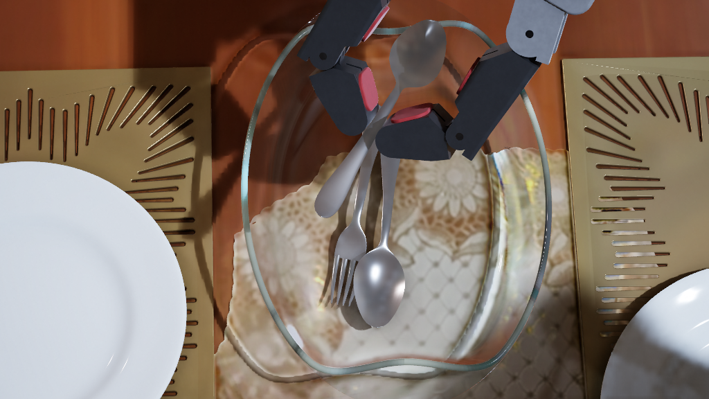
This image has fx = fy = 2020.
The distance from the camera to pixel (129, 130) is 1.68 m.
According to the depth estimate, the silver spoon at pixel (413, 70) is 1.58 m from the camera.
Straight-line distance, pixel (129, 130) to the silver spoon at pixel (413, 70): 0.26 m.
